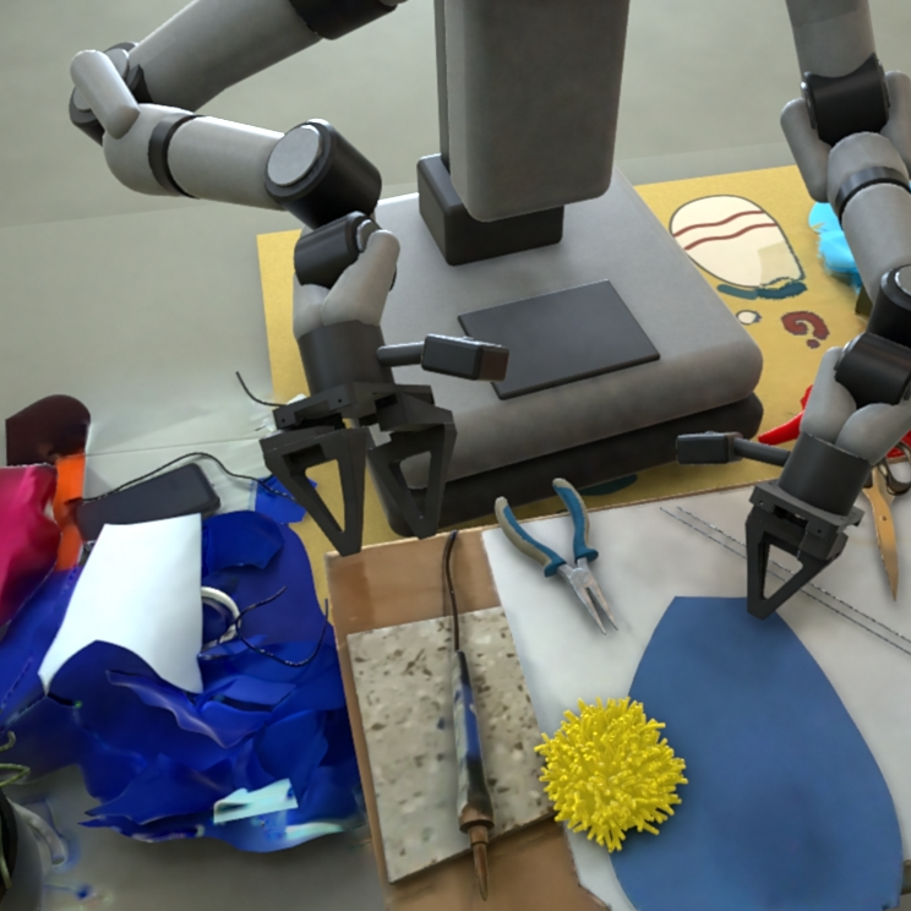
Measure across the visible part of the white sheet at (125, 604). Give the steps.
Actual size ~ 15.1 cm
Endpoints: (55, 605), (201, 603)
Apparent size = sqrt((201 - 55)**2 + (605 - 603)**2) = 146 px
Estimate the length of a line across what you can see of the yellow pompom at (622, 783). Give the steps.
Actual size ~ 9.1 cm
Endpoints: (562, 726), (662, 821)
Apparent size = sqrt((662 - 562)**2 + (821 - 726)**2) = 138 px
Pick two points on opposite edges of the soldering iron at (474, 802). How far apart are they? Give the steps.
Actual size ~ 14.3 cm
Endpoints: (470, 679), (478, 881)
Apparent size = sqrt((478 - 470)**2 + (881 - 679)**2) = 202 px
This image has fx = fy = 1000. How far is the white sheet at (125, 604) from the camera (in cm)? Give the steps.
Distance from the camera = focal length * actual size / apparent size = 1000 * 15.1 / 146 = 103.4 cm
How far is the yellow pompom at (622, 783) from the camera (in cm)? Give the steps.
Distance from the camera = focal length * actual size / apparent size = 1000 * 9.1 / 138 = 65.9 cm
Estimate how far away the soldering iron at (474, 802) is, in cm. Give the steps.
Distance from the camera = focal length * actual size / apparent size = 1000 * 14.3 / 202 = 70.8 cm
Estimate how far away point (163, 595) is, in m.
1.099
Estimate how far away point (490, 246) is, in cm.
126.1
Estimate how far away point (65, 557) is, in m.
1.178
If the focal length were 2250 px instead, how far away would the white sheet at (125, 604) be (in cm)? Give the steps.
Distance from the camera = focal length * actual size / apparent size = 2250 * 15.1 / 146 = 232.7 cm
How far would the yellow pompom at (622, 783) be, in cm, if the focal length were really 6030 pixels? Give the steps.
Distance from the camera = focal length * actual size / apparent size = 6030 * 9.1 / 138 = 397.6 cm
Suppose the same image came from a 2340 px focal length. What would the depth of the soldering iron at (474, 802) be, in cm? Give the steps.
Distance from the camera = focal length * actual size / apparent size = 2340 * 14.3 / 202 = 165.7 cm
